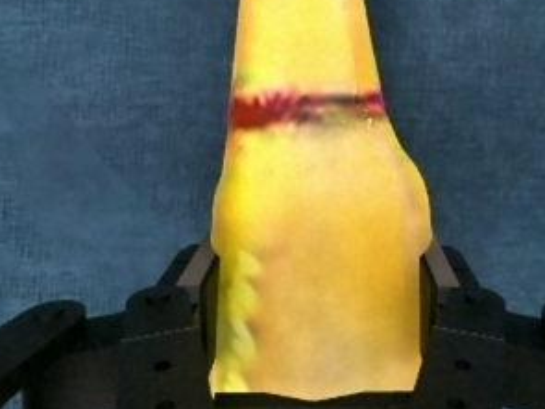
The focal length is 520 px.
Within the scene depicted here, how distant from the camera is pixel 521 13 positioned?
0.15 m

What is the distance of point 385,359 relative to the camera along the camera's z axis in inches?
4.90

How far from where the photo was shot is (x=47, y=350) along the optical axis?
0.10 metres

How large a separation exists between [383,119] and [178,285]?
2.49 inches

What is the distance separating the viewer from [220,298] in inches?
5.23

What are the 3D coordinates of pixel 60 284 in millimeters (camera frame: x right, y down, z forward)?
(-72, 26, 207)

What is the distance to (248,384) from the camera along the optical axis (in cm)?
12.7

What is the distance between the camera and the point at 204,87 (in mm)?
177

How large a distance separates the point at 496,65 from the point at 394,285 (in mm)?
87

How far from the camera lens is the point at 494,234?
0.18 meters

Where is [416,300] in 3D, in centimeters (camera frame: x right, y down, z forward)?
(3.6, 2.3, 12.9)

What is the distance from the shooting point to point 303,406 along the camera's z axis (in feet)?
0.28

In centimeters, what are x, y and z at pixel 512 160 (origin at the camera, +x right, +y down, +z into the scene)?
(8.4, -1.5, 17.1)

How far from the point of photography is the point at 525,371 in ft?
0.33
